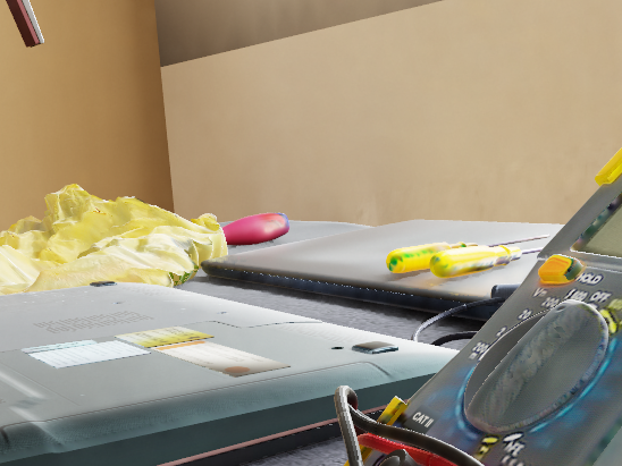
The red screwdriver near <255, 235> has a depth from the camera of 980 mm.
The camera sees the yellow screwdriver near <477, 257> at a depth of 580 mm.
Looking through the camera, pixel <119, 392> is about 327 mm away.
